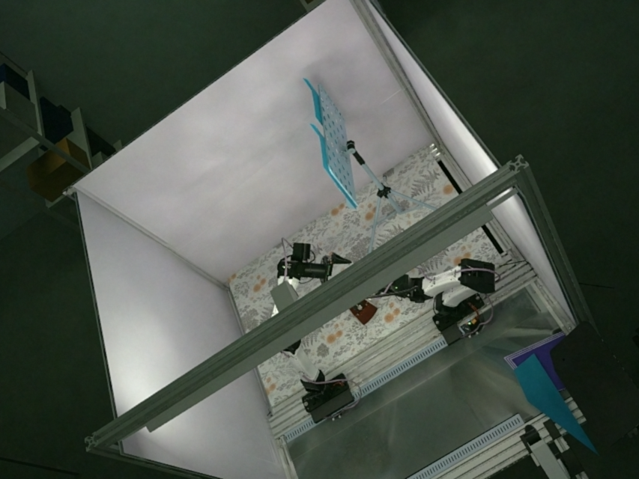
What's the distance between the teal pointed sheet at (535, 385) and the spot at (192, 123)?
It comes to 1.52 metres.
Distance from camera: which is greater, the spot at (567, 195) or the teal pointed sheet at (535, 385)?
The spot at (567, 195), by depth.
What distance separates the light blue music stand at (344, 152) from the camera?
2.46 metres, roughly.
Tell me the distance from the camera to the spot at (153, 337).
Close to 2.34 metres.
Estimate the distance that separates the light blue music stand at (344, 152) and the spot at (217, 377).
My estimate is 1.00 metres.
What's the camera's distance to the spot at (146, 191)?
Around 2.62 metres.
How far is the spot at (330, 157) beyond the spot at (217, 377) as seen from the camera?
The spot at (330, 157) is 0.48 metres farther back.
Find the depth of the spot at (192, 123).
Estimated at 2.47 metres.
